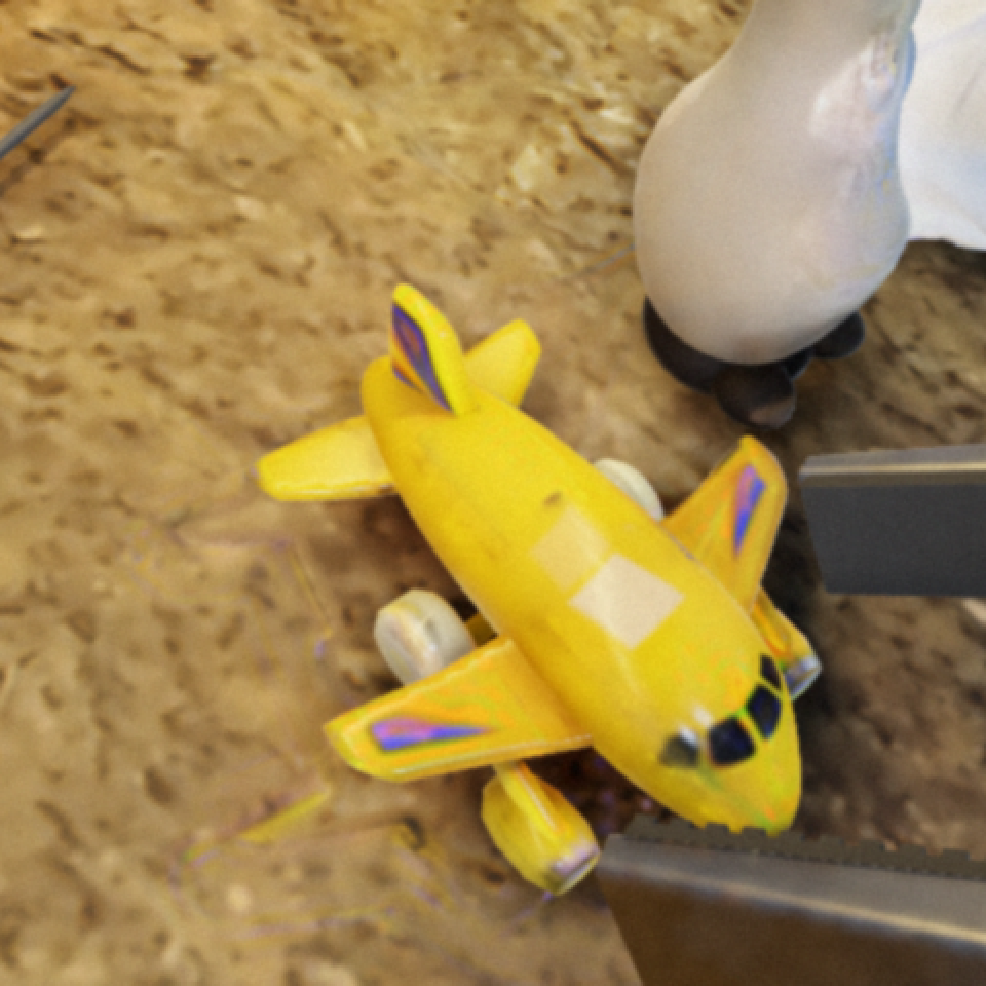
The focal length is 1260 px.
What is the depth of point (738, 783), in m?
0.228
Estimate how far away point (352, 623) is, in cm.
27.5
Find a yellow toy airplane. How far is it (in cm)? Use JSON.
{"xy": [695, 703], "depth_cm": 22.5}
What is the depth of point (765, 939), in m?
0.126
